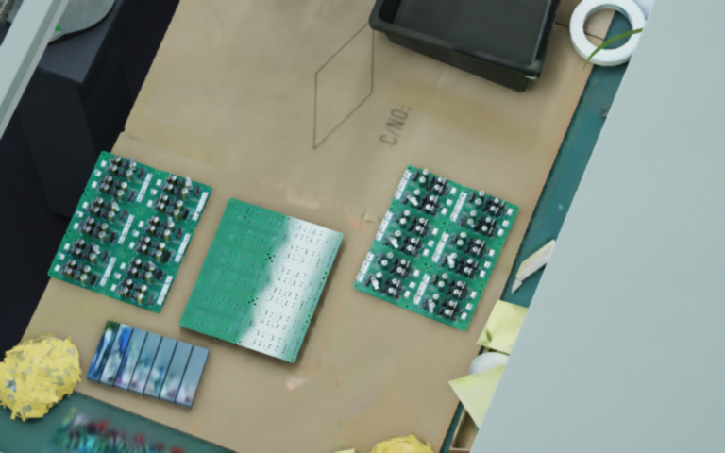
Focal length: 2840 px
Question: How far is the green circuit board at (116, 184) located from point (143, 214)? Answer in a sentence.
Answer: In the real scene, the green circuit board at (116, 184) and point (143, 214) are separated by 0.06 m, point to point.

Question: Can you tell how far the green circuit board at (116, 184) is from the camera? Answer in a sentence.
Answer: The estimated depth of the green circuit board at (116, 184) from the camera is 4.14 m.

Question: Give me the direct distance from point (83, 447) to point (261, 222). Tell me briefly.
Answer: Straight-line distance, point (83, 447) to point (261, 222): 0.41 m.

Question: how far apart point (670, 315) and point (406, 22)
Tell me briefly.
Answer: Straight-line distance, point (670, 315) to point (406, 22): 1.27 m.

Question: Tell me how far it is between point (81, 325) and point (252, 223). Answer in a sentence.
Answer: Between point (81, 325) and point (252, 223), the distance is 0.29 m.

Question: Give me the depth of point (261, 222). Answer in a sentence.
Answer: From the lens, point (261, 222) is about 4.09 m away.

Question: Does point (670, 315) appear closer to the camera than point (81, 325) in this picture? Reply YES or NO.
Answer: YES.

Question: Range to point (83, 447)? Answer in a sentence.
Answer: Measured from the camera, point (83, 447) is 4.00 m away.

